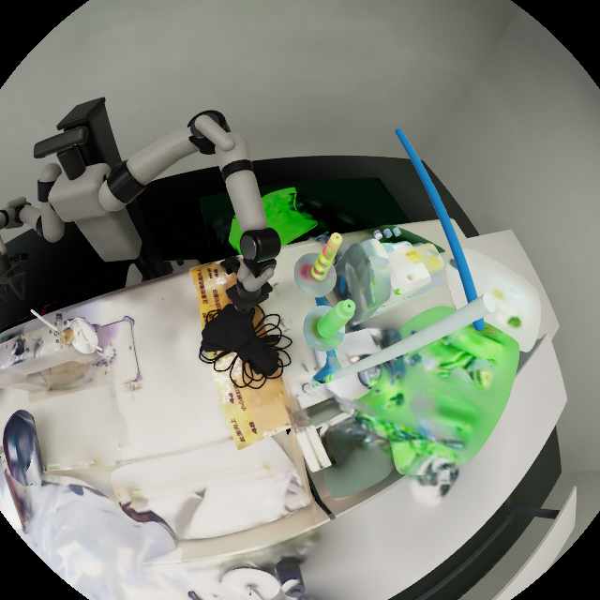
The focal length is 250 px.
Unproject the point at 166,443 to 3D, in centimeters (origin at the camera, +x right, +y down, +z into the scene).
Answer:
(-36.7, 39.5, 54.9)

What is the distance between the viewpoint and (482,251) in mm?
1377

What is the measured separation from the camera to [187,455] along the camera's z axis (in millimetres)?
619

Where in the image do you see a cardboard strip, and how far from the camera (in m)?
(256, 417), 0.629 m

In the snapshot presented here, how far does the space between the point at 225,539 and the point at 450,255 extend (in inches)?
57.84

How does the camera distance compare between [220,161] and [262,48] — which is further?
[262,48]

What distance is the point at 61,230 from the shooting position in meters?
0.525

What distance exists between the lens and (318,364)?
0.734 meters

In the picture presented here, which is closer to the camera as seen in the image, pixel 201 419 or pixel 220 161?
pixel 220 161

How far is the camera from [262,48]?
1101mm

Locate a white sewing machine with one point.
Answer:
(79,369)

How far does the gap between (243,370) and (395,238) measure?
79.5cm

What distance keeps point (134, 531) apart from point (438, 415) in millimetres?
1074

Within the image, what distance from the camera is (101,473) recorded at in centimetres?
54.7

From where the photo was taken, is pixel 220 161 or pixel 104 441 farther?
pixel 104 441

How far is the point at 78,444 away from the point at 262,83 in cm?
228.5

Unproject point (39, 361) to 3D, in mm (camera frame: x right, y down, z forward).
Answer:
(-616, 145, 356)

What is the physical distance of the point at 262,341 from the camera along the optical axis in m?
0.686

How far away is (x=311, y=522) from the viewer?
54.2 centimetres

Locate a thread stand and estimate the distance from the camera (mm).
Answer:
[450,322], 180 mm

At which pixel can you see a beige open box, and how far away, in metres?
[291, 527], 0.542 metres
